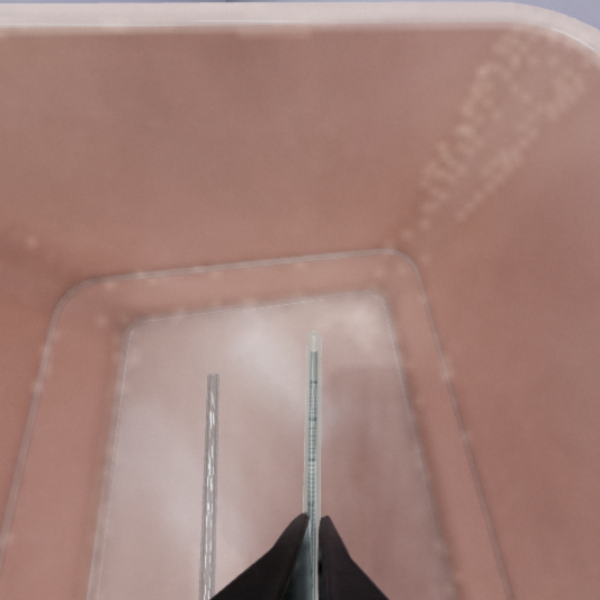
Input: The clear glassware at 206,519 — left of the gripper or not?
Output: yes
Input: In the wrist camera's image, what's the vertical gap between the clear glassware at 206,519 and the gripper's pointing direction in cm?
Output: 3.9 down
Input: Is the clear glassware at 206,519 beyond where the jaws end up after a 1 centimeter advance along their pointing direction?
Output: yes
